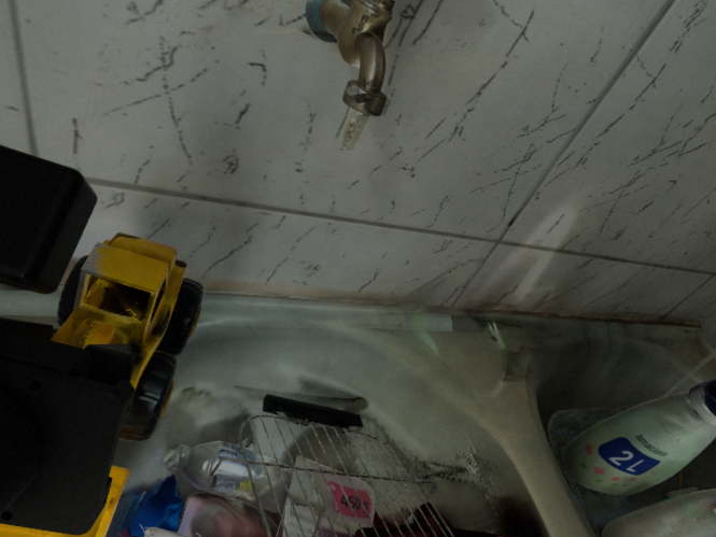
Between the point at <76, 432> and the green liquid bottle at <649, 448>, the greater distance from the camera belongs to the green liquid bottle at <649, 448>.
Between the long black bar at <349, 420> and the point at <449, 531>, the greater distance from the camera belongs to the long black bar at <349, 420>.
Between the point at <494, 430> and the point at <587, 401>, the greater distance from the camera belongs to the point at <587, 401>.
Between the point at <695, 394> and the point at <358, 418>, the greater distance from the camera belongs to the point at <358, 418>.
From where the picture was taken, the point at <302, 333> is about 55.5 centimetres away.
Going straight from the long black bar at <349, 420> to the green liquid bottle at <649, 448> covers 36.8 centimetres.
